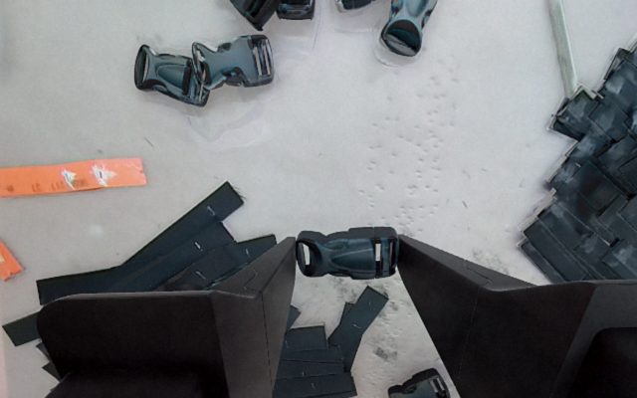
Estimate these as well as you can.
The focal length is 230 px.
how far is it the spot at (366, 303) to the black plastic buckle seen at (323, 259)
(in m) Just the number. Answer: 0.101
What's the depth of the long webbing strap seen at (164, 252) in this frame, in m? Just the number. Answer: 0.175
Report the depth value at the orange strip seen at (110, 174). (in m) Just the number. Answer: 0.165
